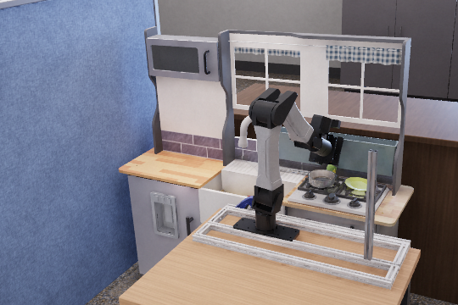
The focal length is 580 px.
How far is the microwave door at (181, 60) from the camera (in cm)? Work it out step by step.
Physical size: about 15.3 cm
Endpoints: (181, 78), (183, 39)
Apparent size = sqrt((183 - 181)^2 + (78 - 39)^2) = 39 px
Depth = focal length * physical size / apparent size = 580 * 15.3 / 39 = 227.5 cm
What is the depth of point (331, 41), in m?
1.983
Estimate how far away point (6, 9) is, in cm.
179.8
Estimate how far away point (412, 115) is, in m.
2.292
